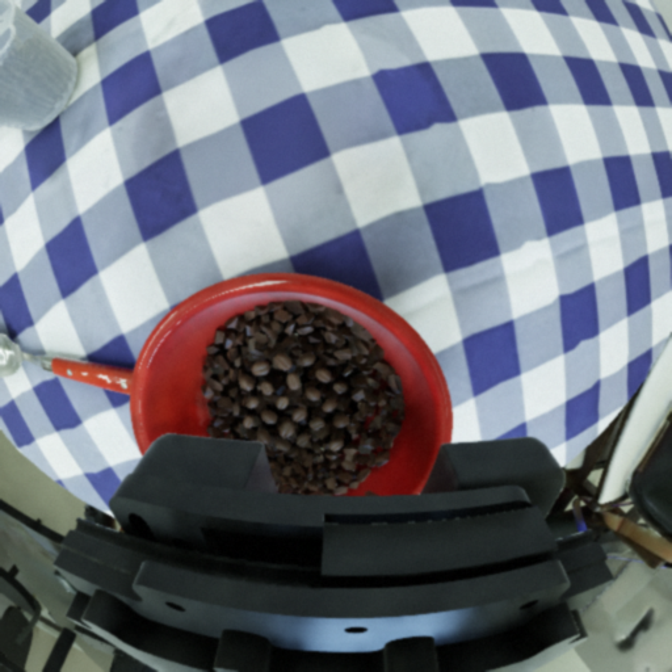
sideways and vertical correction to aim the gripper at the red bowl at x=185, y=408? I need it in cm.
9.4 cm left, 2.1 cm up
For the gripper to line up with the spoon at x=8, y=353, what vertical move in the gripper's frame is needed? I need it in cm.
4.6 cm up
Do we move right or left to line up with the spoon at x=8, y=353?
left
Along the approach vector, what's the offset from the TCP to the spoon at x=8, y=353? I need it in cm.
4.9 cm
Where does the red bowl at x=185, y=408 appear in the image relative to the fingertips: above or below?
above
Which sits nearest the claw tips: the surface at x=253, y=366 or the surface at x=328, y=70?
the surface at x=253, y=366
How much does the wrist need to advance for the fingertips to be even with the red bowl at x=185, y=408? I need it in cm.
4.1 cm
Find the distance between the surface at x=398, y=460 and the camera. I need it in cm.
18.4 cm
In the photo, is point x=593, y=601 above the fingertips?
no
